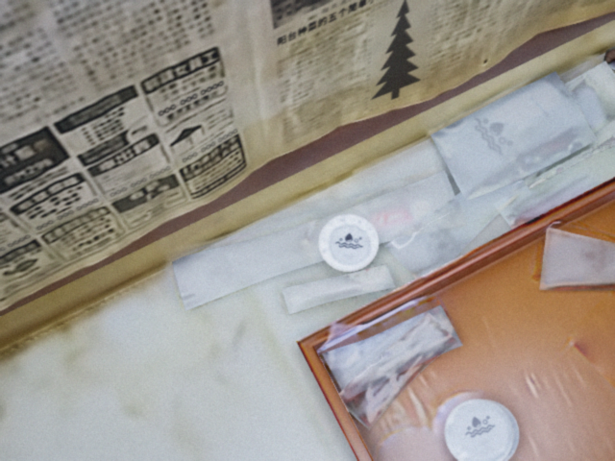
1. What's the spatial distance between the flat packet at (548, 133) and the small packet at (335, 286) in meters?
0.189 m.
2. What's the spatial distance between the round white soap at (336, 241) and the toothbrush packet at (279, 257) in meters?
0.042 m.
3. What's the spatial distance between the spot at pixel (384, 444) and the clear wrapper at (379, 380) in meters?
0.041 m.
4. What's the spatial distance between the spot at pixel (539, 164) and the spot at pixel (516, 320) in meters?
0.112 m.
